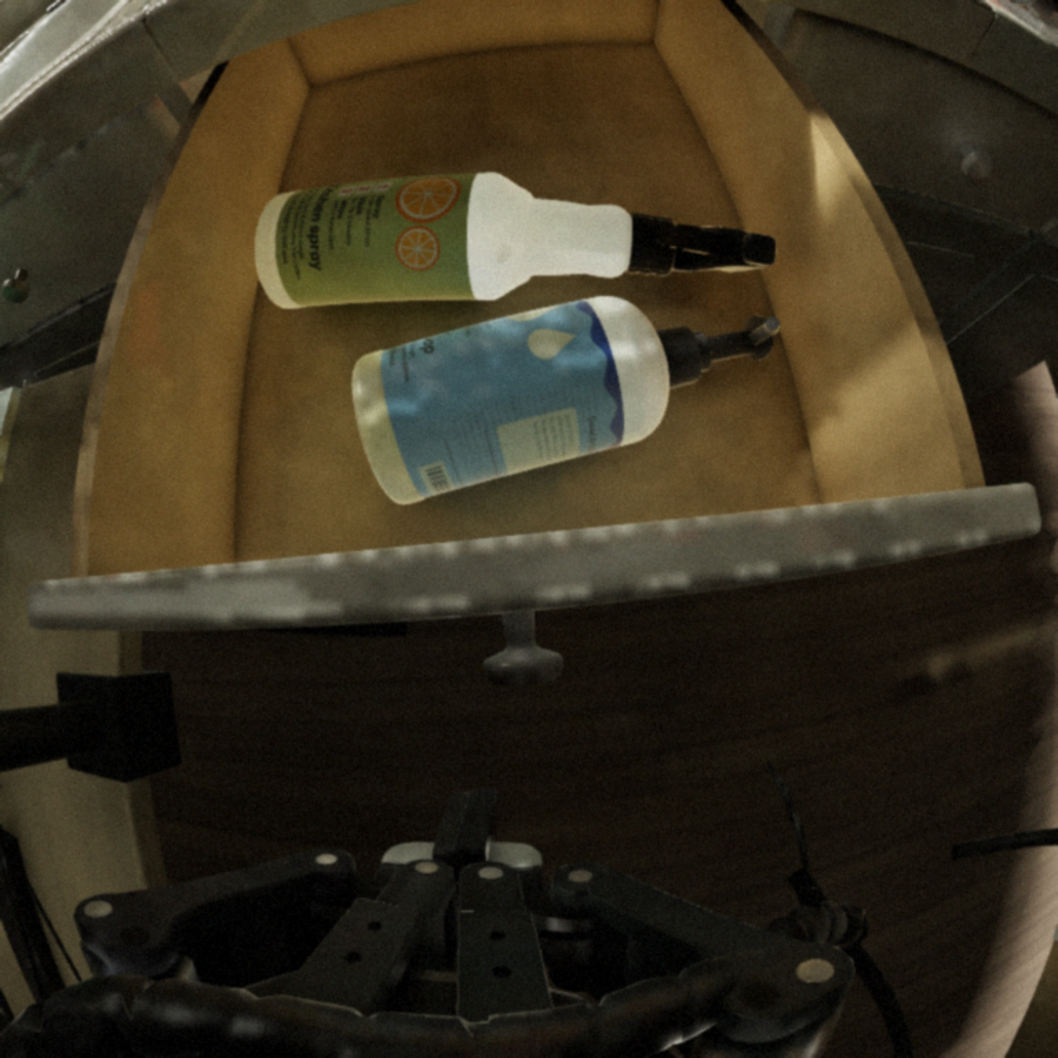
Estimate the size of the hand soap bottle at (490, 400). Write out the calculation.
Actual size ≈ 12.0 cm
Edge pixels: (360, 436), (665, 353)
Size in the image = √((665 - 360)² + (436 - 353)²) = 316 px
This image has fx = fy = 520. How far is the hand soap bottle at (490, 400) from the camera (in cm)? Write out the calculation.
Depth = focal length × actual size / size in the image = 520 × 12.0 / 316 = 19.7 cm
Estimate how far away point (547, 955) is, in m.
0.076
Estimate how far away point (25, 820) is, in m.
0.229
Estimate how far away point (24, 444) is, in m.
0.284
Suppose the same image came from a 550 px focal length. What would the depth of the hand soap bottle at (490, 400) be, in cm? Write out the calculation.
Depth = focal length × actual size / size in the image = 550 × 12.0 / 316 = 20.9 cm
